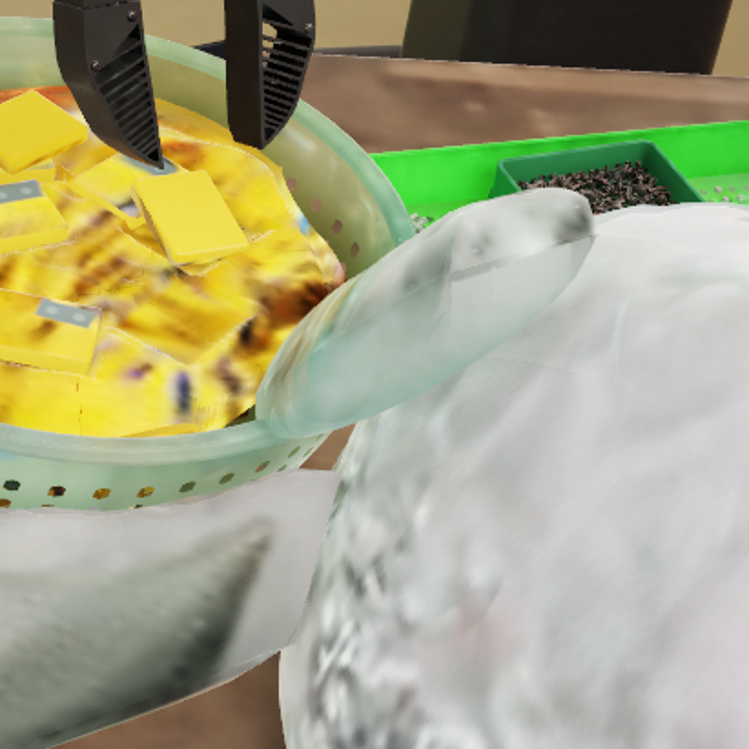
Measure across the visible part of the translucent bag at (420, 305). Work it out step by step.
Actual span ~ 4.4 cm
Edge pixels: (386, 254), (462, 369)
Span in pixels = sqrt((462 - 386)**2 + (369 - 254)**2) = 138 px
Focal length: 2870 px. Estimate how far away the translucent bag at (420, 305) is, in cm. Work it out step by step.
Distance = focal length * actual span / span in pixels = 2870 * 4.4 / 138 = 91.5 cm
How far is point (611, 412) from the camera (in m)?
0.880
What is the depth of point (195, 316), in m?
1.021
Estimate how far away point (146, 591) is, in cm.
91.9
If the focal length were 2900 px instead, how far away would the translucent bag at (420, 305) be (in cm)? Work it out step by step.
Distance = focal length * actual span / span in pixels = 2900 * 4.4 / 138 = 92.5 cm
